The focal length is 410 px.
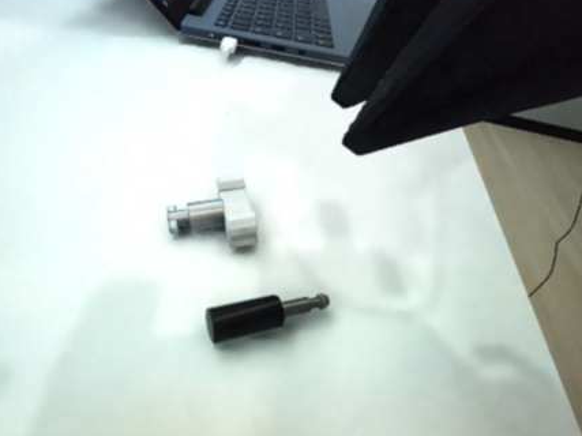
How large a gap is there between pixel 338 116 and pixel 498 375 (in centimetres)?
19.6

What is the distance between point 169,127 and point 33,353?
0.15 m

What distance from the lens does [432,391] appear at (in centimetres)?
14.4

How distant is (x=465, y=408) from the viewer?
5.56 inches

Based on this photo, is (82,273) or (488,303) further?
(488,303)

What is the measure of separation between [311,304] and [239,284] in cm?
3.1

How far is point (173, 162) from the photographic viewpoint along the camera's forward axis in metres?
0.21

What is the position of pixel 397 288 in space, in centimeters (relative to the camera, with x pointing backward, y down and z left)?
(-17.8, 3.1, -4.6)

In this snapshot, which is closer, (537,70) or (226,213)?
(537,70)

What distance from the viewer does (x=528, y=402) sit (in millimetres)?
148

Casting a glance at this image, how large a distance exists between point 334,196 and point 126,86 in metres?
0.16

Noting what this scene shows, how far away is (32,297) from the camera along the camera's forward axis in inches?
5.52

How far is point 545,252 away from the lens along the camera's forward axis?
1488mm

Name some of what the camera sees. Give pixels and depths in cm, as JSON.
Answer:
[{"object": "black cylinder", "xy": [258, 315], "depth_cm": 13.9}, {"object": "knob", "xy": [246, 229], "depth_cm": 16.8}]

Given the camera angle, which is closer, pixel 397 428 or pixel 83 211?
pixel 397 428

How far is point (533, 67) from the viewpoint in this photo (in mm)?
106

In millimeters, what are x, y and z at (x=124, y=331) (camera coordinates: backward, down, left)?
(-137, 39, 58)

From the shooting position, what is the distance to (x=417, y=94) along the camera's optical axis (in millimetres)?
113
